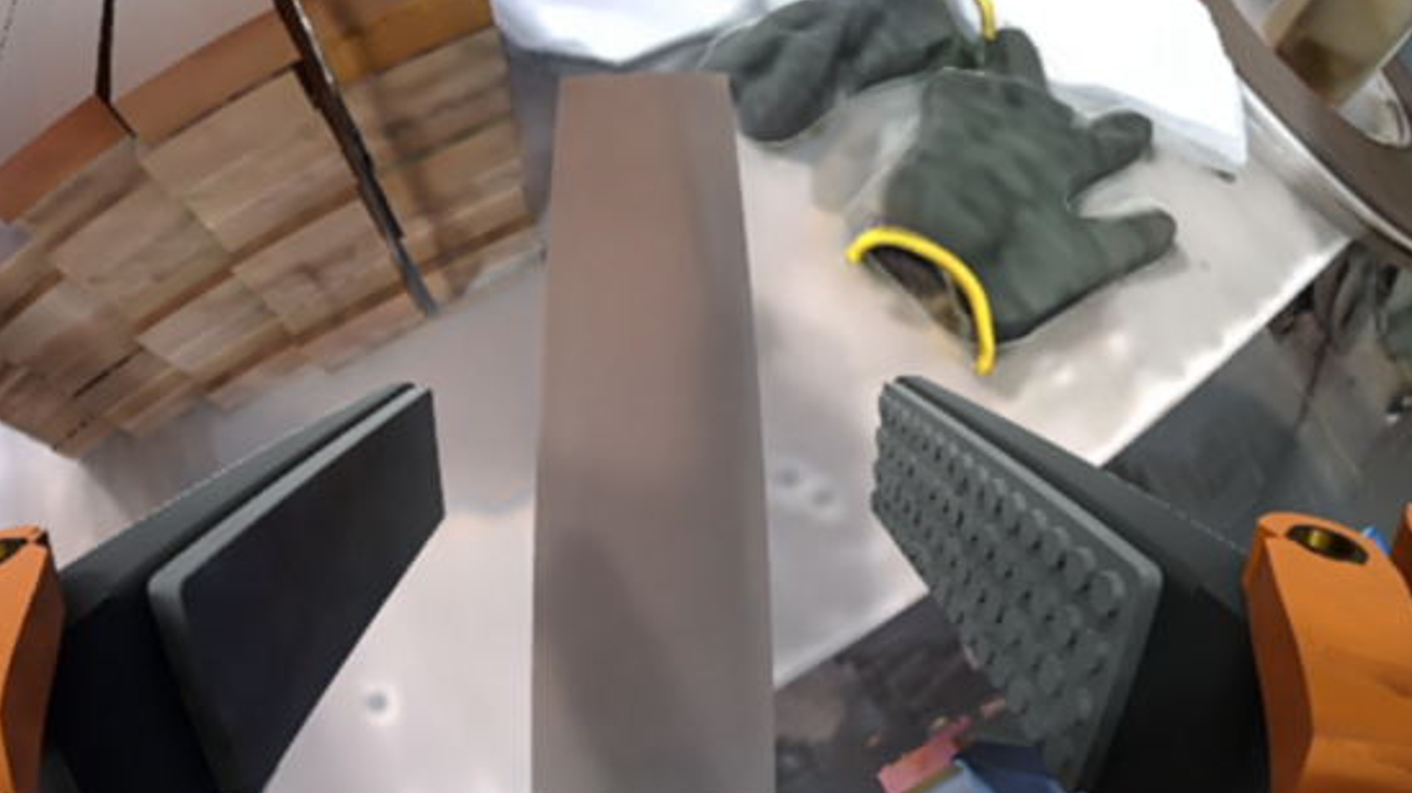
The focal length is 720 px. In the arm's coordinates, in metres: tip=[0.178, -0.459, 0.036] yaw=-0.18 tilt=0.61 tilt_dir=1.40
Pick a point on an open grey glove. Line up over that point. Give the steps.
Open grey glove: pixel (985, 238)
Going straight down, the gripper lands at: (657, 489)
Offset right in the picture ≈ 0.135 m
Offset up in the picture ≈ 0.126 m
Picture right, in the arm's axes = (cos(yaw), sin(yaw)) = (cos(-0.18), sin(-0.18)) = (0.984, -0.179)
Picture up, in the arm's axes = (-sin(yaw), cos(yaw)) = (0.179, 0.984)
Move = offset right × picture right + offset up × picture up = 0.135 × (0.984, -0.179) + 0.126 × (0.179, 0.984) = (0.155, 0.100) m
New position = tip + move = (0.178, -0.459) + (0.155, 0.100) = (0.333, -0.359) m
Distance to move = √(0.155² + 0.100²) = 0.184 m
Lined up before moving (within 0.02 m)? 0.184 ≥ 0.02, so no
